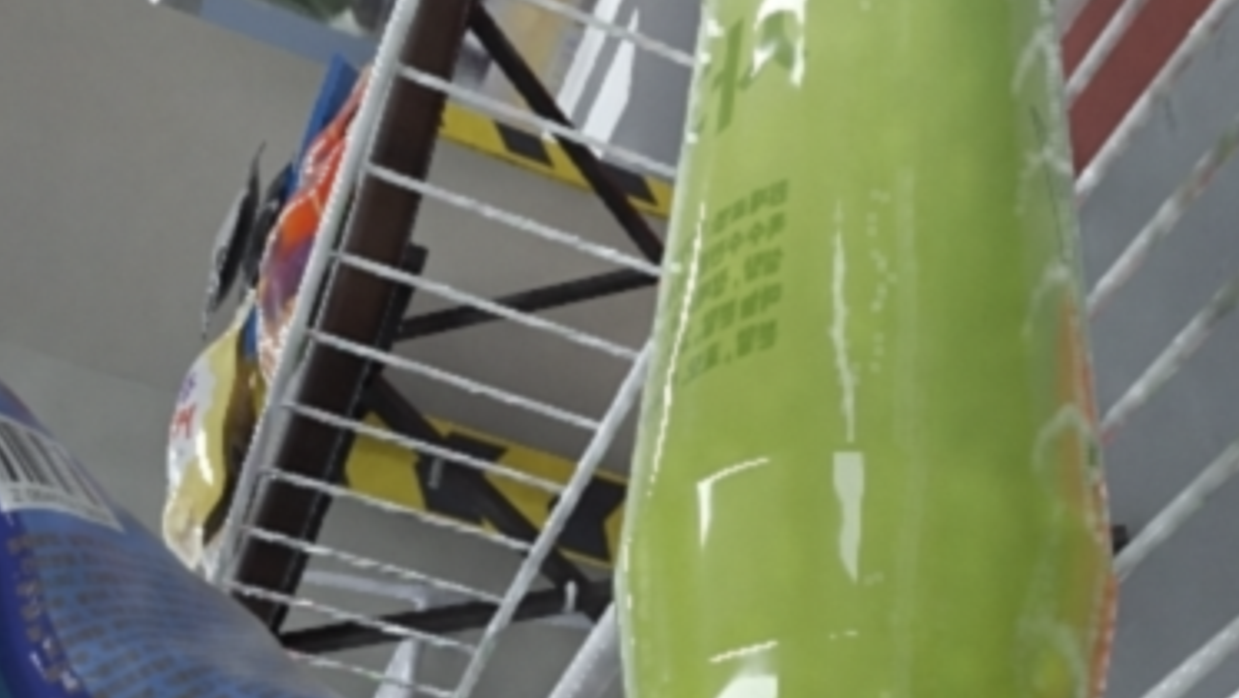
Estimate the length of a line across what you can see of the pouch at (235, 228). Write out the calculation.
Real size ~ 24.9 cm
Endpoints: (202, 336), (261, 146)
Apparent size = sqrt((261 - 202)**2 + (336 - 146)**2) = 199 px
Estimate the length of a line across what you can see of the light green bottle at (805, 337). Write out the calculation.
Real size ~ 3.7 cm
Endpoints: (651, 329), (1092, 352)
Apparent size = sqrt((1092 - 651)**2 + (352 - 329)**2) = 442 px
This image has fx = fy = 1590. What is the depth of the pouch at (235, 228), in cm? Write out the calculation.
Depth = focal length * real size / apparent size = 1590 * 24.9 / 199 = 198.9 cm
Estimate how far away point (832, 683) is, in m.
0.103
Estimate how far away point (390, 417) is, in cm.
129.4
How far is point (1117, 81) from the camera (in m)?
1.734
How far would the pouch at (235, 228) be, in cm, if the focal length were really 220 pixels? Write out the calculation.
Depth = focal length * real size / apparent size = 220 * 24.9 / 199 = 27.5 cm
